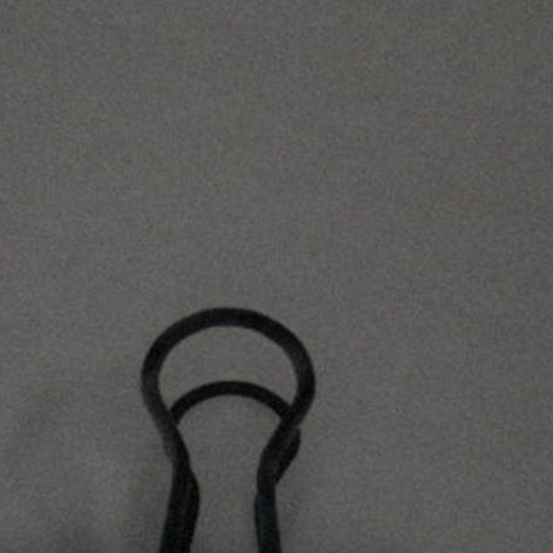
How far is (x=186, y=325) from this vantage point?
0.436 ft

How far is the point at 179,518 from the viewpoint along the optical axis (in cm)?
13.5

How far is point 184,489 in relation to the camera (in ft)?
0.442

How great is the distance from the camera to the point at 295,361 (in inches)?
5.25

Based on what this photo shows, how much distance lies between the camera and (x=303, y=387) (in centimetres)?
13.4

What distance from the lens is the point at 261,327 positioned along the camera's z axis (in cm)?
13.3

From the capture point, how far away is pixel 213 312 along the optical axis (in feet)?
0.436
